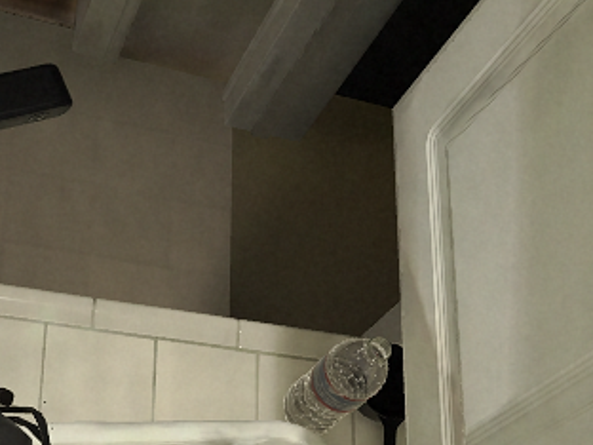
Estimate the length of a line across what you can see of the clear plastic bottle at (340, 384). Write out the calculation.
Actual span ~ 6.1 cm
Opposite edges: (318, 361), (360, 406)
Span in pixels = sqrt((360 - 318)**2 + (406 - 361)**2) = 62 px
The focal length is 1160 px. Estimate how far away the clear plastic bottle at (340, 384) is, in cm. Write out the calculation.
Depth = focal length * actual span / span in pixels = 1160 * 6.1 / 62 = 114.1 cm
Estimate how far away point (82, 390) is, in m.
1.161
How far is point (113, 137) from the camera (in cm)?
231.9
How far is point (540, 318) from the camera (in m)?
0.643
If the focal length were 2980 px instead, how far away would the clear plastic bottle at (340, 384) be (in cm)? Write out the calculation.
Depth = focal length * actual span / span in pixels = 2980 * 6.1 / 62 = 293.2 cm
